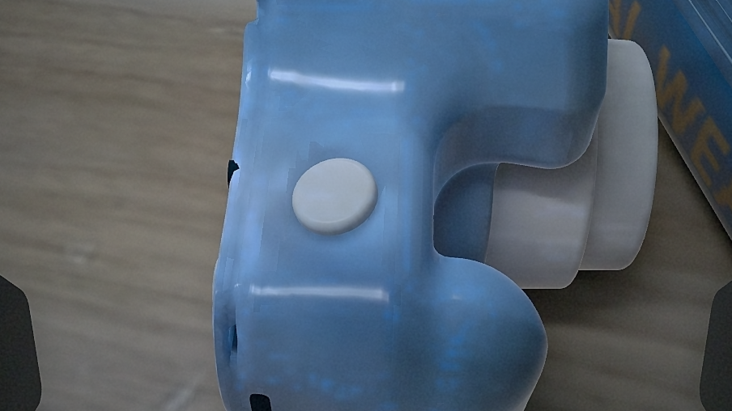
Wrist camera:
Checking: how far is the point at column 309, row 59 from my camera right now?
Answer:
0.087 meters
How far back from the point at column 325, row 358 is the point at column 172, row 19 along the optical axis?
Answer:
0.091 meters
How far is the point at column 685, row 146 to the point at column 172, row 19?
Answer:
0.093 meters
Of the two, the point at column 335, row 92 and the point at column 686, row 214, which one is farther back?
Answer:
the point at column 686, row 214
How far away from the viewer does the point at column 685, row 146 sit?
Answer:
0.129 meters
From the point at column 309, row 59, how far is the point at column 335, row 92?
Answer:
0.004 meters
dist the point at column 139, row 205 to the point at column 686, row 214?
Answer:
0.084 meters
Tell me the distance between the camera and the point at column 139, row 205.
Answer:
0.143 meters
